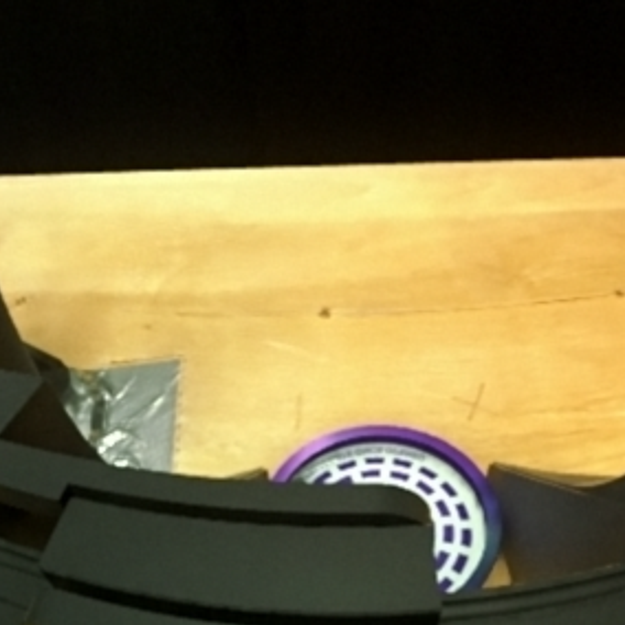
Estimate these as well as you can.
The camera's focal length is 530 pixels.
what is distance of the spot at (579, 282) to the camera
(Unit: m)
0.225 m
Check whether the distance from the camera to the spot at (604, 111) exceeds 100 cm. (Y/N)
N
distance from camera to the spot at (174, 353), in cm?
21.4 cm
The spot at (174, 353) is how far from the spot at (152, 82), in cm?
43.0 cm
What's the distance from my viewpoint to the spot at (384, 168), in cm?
33.3 cm
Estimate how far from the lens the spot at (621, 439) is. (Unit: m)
0.159 m
